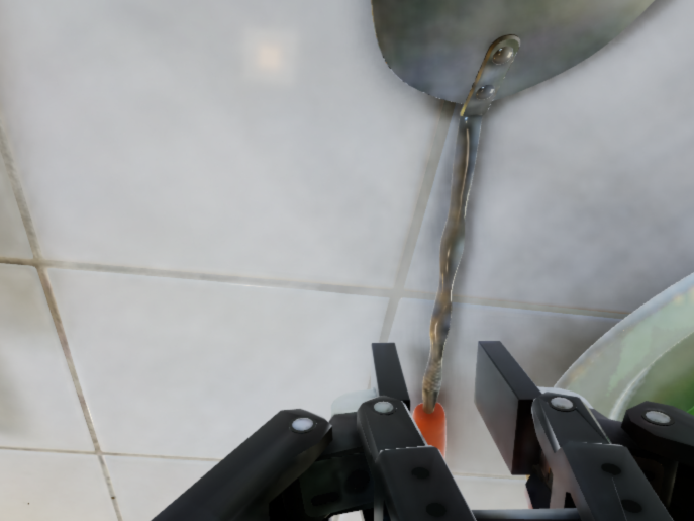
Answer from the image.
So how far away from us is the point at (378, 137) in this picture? Close to 13.9 cm.
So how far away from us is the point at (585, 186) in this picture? Close to 14.9 cm.
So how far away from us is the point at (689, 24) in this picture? Close to 12.2 cm.
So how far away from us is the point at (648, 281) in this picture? Close to 17.3 cm.
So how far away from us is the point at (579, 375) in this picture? Close to 16.3 cm.
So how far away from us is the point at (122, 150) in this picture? Close to 14.1 cm.
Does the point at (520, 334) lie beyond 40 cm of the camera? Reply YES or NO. NO.
